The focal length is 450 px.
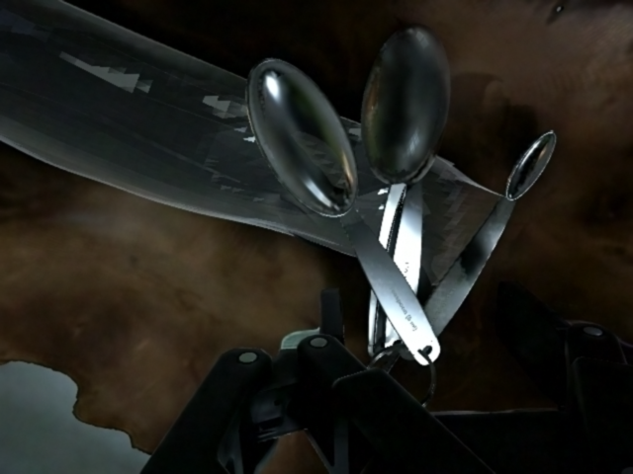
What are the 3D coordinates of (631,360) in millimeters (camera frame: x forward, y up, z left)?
(114, -31, -80)

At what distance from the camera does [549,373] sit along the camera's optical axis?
0.420 ft

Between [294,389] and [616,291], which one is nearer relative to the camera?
[294,389]

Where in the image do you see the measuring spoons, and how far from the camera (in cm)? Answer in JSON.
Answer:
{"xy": [416, 71], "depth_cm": 12.2}

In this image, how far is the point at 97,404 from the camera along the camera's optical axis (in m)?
0.169

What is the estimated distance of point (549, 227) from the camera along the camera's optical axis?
6.18 inches

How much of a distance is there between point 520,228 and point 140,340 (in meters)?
0.152

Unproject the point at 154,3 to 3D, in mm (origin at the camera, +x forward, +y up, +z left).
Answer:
(136, 71, 49)

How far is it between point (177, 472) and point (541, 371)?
10.6 cm

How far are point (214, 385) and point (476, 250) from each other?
0.343ft

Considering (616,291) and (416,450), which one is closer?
(416,450)

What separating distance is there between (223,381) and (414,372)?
11.6 centimetres

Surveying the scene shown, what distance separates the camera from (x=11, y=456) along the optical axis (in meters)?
0.246

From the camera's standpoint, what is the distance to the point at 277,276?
0.614 feet

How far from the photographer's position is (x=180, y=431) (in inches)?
3.49

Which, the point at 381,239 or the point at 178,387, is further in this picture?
the point at 178,387

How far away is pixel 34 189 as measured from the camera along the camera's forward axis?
14.2cm

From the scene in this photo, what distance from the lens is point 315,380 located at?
0.353 feet
